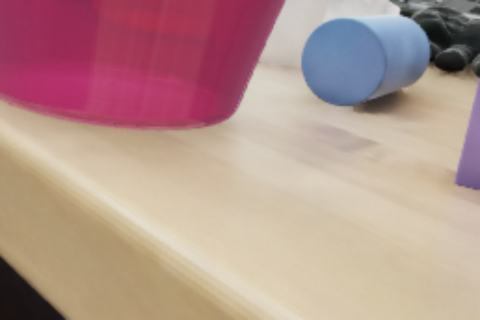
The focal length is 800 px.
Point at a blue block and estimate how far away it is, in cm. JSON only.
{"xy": [350, 67], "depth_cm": 34.7}
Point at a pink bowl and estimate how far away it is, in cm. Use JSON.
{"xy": [136, 49], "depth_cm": 24.2}
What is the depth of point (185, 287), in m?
0.169
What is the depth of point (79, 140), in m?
0.243
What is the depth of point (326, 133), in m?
0.298
